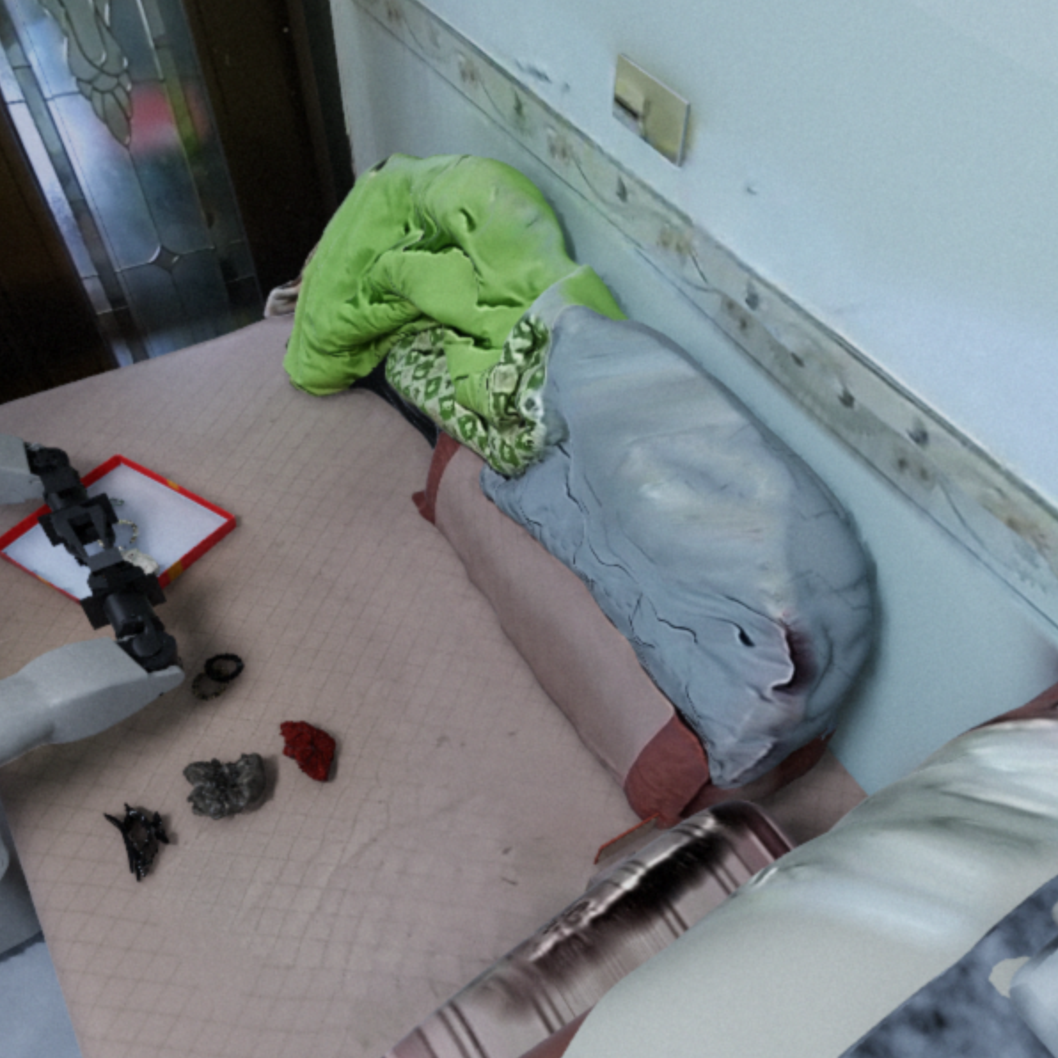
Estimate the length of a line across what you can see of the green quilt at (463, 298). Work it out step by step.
Physical size ≈ 42.7 cm
Endpoints: (419, 409), (516, 170)
Apparent size = sqrt((516 - 419)^2 + (409 - 170)^2) = 258 px
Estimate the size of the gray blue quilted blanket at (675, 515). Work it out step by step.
Physical size ≈ 63.7 cm
Endpoints: (548, 356), (837, 718)
Apparent size = sqrt((837 - 548)^2 + (718 - 356)^2) = 463 px
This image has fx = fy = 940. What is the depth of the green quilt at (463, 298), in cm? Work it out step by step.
Distance from the camera = focal length * physical size / apparent size = 940 * 42.7 / 258 = 155.6 cm
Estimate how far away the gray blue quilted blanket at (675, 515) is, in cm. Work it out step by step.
Distance from the camera = focal length * physical size / apparent size = 940 * 63.7 / 463 = 129.3 cm
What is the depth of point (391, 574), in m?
1.63
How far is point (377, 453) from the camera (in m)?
1.80
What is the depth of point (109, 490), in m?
1.67
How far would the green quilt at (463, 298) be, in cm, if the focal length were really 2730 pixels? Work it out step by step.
Distance from the camera = focal length * physical size / apparent size = 2730 * 42.7 / 258 = 451.8 cm
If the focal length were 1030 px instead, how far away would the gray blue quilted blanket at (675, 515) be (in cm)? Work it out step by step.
Distance from the camera = focal length * physical size / apparent size = 1030 * 63.7 / 463 = 141.7 cm
